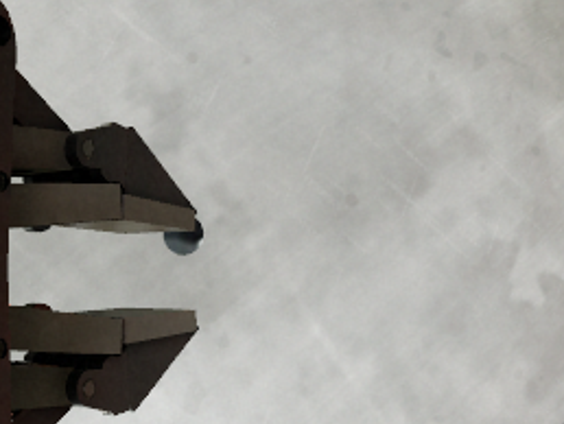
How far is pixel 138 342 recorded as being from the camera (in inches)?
5.48

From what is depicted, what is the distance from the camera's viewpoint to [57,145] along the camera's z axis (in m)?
0.12

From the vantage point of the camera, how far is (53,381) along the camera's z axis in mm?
114

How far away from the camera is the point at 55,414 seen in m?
0.11

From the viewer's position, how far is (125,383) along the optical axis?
0.13 metres
